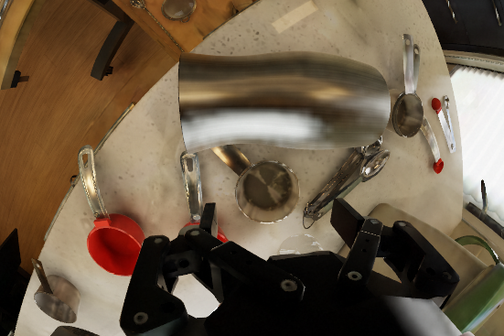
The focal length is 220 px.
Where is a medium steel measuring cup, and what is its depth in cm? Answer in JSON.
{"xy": [273, 191], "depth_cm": 24.3}
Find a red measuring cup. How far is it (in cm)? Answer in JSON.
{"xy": [119, 251], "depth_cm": 25.3}
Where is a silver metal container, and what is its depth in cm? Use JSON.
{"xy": [331, 102], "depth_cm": 13.4}
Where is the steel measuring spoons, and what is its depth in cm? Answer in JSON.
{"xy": [321, 202], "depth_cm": 26.6}
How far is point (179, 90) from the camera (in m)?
0.12
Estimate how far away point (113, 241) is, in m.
0.24
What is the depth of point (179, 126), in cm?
20.4
